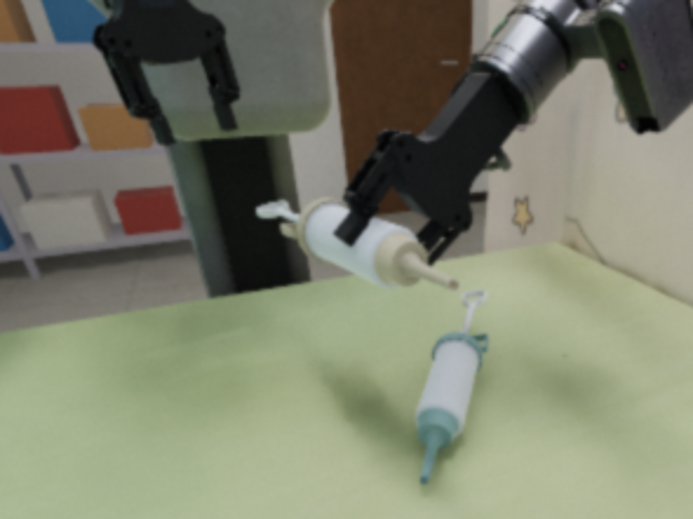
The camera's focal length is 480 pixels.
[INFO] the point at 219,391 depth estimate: 19.6 inches
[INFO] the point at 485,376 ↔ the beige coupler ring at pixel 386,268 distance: 9.0 inches
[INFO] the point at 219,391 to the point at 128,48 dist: 11.5 inches
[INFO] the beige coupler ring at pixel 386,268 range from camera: 12.1 inches
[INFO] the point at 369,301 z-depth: 26.3 inches
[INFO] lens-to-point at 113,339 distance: 25.0 inches
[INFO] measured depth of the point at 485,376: 18.3 inches
